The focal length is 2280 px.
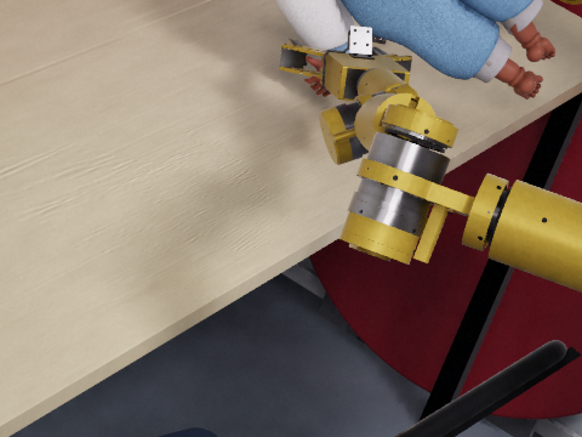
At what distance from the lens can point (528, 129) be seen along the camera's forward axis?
11.655 feet

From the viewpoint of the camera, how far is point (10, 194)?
2.481 metres

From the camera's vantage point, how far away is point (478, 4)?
2.784 m

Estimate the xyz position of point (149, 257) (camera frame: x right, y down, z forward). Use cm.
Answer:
(-15.3, 4.3, 246.2)

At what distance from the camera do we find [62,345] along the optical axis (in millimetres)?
2274

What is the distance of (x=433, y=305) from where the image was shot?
3.740 m

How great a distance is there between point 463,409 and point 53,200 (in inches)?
22.06

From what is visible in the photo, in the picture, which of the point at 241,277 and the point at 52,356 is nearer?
the point at 52,356

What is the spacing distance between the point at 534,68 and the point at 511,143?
0.390 meters

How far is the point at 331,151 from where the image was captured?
2.501 m

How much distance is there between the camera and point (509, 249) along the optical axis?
2.191 m

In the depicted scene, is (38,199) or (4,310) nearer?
(4,310)

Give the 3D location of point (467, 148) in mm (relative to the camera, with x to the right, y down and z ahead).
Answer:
(227, -90, 2922)

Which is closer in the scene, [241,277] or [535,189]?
[535,189]

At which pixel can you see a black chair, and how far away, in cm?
[501, 392], 225.3 cm

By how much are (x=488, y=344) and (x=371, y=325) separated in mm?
216

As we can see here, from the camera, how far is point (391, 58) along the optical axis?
2.731 meters

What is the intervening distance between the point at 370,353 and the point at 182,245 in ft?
4.533
